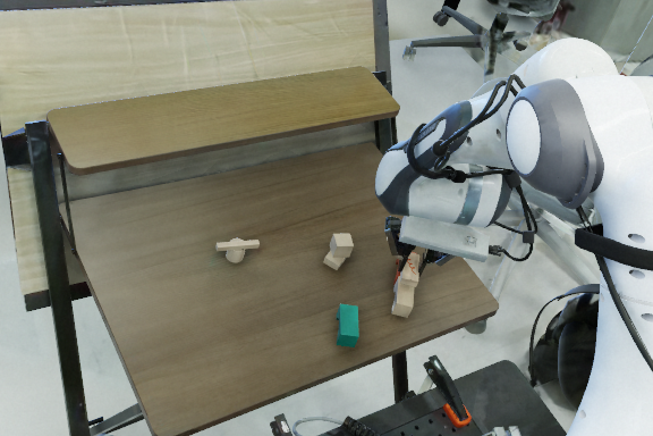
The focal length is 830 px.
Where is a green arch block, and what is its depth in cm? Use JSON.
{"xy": [345, 332], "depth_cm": 129.8}
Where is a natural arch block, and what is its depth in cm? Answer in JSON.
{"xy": [406, 295], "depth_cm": 139.1}
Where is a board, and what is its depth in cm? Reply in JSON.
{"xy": [231, 42], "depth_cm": 153.7}
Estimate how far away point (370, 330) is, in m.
1.351
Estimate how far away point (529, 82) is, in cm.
86.6
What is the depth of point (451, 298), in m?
1.456
